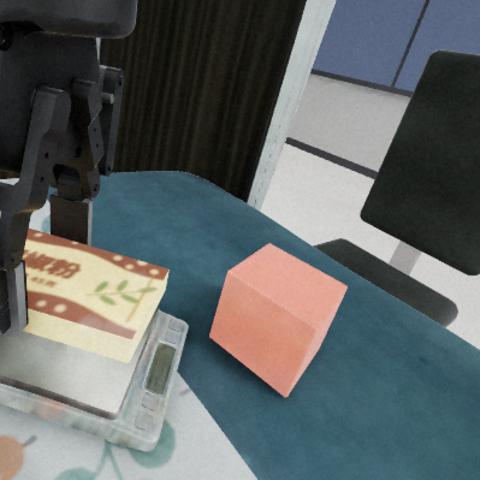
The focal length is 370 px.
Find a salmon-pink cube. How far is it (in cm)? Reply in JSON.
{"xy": [255, 323], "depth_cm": 26.7}
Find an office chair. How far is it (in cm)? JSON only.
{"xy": [440, 205], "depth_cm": 95.5}
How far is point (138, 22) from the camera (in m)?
0.748
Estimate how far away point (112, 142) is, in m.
0.209
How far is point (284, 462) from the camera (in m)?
0.223
